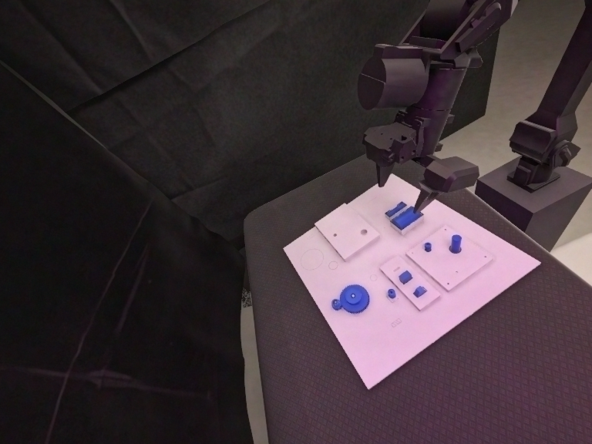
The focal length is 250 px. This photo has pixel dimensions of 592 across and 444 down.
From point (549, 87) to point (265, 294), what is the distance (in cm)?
69.0

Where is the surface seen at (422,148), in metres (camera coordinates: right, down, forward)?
(0.177, -0.103, 0.346)

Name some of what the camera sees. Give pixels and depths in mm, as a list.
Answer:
- white board [364, 225]: 624 mm

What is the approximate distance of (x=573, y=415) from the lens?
0.329m

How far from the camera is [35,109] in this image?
2.680 feet

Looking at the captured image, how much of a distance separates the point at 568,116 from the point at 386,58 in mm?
395

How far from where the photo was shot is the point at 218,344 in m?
1.172

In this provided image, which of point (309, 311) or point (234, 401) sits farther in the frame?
point (234, 401)

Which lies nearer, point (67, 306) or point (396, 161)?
point (396, 161)

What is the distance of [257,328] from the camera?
1.916ft

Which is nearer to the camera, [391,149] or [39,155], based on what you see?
[391,149]

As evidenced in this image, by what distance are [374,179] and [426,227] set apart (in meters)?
0.231

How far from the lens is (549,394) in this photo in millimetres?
348

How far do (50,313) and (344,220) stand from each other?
0.793 metres

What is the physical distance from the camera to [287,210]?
0.801 meters

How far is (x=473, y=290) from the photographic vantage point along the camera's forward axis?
0.456m

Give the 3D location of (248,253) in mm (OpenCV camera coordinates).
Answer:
(-144, 95, 750)

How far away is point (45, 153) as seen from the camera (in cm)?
78.3
